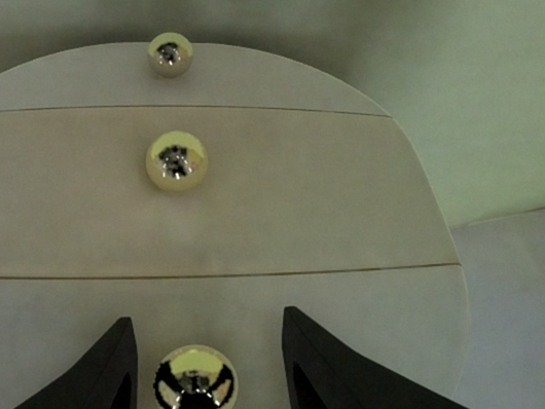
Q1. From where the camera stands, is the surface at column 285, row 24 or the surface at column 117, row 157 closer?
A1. The surface at column 117, row 157

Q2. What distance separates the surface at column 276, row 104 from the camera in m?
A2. ~0.193 meters

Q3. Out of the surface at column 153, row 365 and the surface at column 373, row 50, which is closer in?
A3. The surface at column 153, row 365

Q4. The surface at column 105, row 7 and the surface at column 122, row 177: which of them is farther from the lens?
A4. The surface at column 105, row 7

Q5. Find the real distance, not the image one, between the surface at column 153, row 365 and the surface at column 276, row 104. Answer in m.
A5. ~0.125 meters

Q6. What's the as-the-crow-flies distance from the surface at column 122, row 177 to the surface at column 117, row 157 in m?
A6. ~0.010 meters

